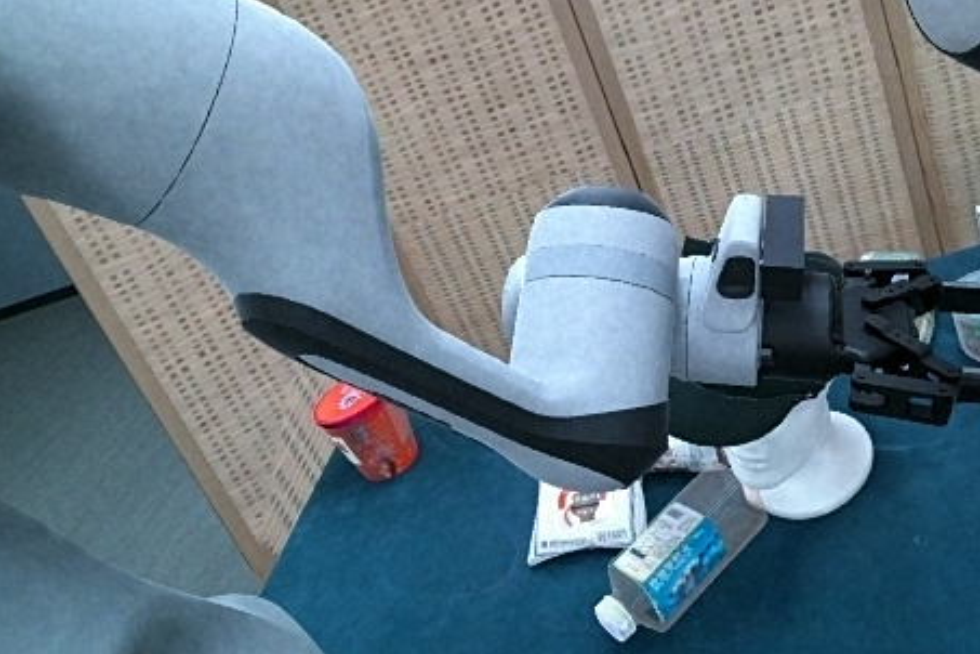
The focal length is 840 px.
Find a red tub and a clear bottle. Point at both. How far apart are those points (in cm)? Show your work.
Red tub: at (396, 447), depth ~ 116.6 cm
Clear bottle: at (682, 540), depth ~ 79.8 cm
Offset in the image plane ~ 35.9 cm
Depth offset = 116.6 - 79.8 = 36.8 cm
Distance = sqrt(offset in the image plane**2 + depth offset**2) = sqrt(35.9**2 + 36.8**2) = 51.4 cm
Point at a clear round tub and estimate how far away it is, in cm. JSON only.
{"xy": [976, 336], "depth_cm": 94.3}
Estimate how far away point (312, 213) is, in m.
0.35
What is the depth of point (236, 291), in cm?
37.0
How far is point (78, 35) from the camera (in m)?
0.29
